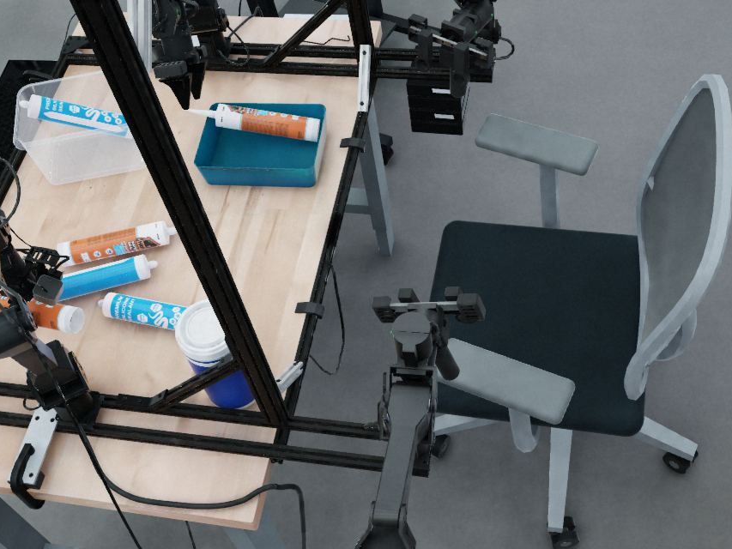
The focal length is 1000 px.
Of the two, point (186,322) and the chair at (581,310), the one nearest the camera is point (186,322).
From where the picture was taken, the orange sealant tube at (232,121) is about 209 centimeters away.
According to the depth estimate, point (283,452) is 171 centimeters from the camera.
